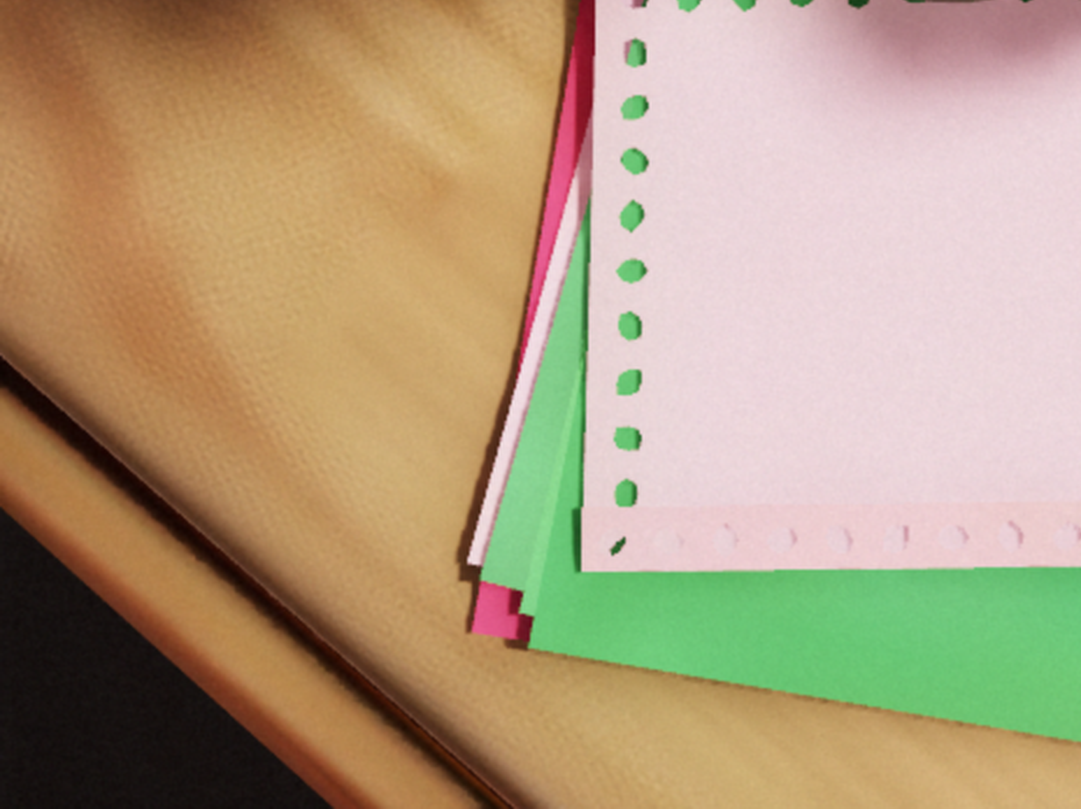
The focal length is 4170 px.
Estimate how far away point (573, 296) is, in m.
0.733
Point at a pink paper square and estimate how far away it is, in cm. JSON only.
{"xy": [903, 198], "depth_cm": 73.0}
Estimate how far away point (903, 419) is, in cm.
72.1
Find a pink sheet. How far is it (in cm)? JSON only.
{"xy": [924, 524], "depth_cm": 71.4}
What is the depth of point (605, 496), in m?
0.721
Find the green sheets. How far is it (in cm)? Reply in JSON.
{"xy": [540, 487], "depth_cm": 72.5}
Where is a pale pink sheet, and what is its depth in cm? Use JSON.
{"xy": [582, 184], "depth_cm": 74.0}
